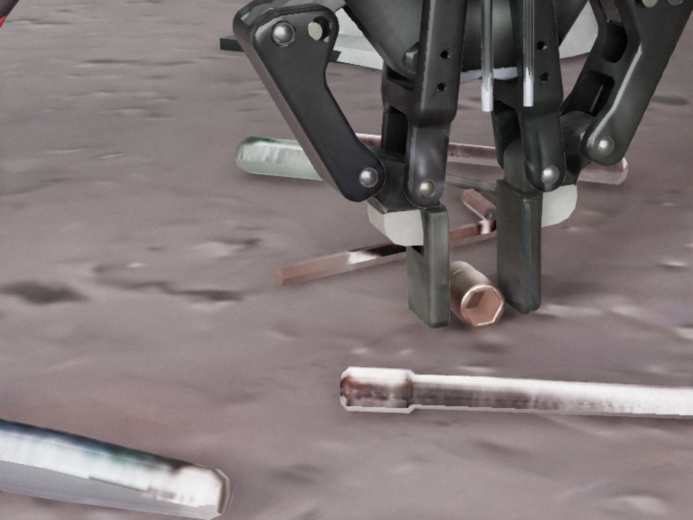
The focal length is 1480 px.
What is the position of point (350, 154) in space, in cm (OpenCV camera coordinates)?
(0.1, -2.9, 41.1)

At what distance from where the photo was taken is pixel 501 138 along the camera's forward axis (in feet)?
1.473

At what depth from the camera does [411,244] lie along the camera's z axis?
1.415 ft

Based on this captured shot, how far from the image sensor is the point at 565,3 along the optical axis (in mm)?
420

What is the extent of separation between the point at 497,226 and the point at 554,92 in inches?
2.13

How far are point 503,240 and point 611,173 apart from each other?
14.5cm

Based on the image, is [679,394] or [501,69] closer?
[679,394]

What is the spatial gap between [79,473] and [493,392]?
111mm

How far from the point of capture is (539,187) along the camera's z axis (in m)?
0.432

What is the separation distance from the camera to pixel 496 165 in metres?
0.619

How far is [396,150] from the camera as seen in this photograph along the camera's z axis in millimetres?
440

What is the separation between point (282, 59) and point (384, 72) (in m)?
0.048

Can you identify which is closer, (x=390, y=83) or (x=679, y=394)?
(x=679, y=394)

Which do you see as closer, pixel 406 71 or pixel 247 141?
pixel 406 71

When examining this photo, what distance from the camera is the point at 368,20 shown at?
0.406m

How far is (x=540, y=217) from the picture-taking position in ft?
1.441

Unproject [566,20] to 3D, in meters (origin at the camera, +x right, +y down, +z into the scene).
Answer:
(0.063, -0.068, 0.422)
